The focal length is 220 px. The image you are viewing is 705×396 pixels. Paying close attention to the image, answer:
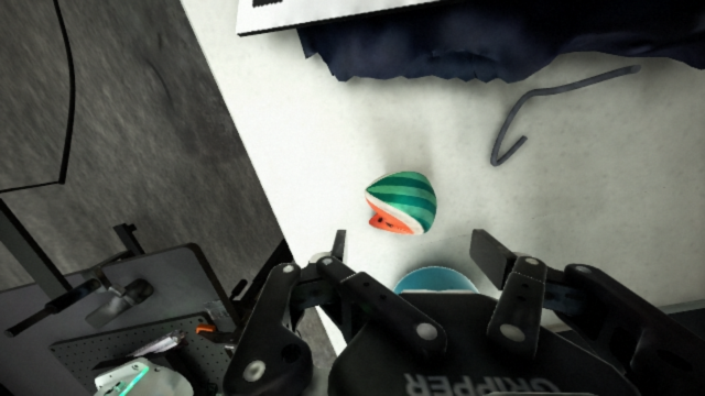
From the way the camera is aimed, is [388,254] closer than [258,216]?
Yes

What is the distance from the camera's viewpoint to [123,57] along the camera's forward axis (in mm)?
1035

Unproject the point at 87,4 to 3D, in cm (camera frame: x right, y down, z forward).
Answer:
(-115.9, -84.6, 97.7)

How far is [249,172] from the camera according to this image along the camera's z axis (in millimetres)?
1173

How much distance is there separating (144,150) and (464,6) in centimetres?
154.8

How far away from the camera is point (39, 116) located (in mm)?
1144

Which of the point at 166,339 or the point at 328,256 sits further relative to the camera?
the point at 166,339

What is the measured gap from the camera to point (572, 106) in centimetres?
21.7

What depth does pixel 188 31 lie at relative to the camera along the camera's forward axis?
986 millimetres

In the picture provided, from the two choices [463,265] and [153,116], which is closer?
[463,265]

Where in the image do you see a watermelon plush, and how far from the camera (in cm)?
(397, 194), 18.2 cm

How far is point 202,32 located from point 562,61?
0.341 m

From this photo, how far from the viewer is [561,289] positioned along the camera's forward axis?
10.1cm

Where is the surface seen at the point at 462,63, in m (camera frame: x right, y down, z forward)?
(0.088, -0.108, 0.179)

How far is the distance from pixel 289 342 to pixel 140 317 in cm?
69.4

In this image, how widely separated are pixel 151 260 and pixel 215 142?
0.834 meters

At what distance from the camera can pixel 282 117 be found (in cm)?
23.6

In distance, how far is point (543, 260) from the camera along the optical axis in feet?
0.887
